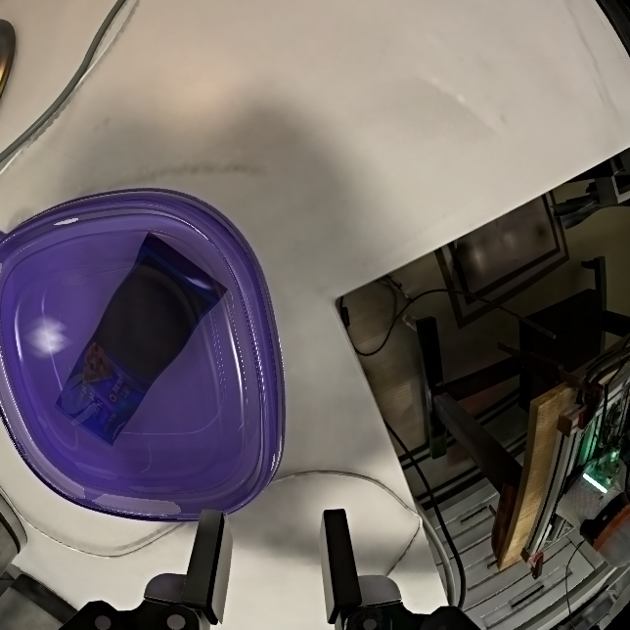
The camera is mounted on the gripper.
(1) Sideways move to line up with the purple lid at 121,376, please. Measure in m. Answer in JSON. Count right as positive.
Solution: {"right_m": -0.072}
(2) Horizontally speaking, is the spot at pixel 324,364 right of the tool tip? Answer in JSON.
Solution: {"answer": true}
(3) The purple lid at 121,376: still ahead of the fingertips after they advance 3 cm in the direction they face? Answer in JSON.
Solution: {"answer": true}
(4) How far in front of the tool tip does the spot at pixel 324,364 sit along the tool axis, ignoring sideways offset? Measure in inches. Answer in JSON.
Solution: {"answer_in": 3.5}
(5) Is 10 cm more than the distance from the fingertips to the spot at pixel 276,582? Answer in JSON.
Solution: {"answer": false}
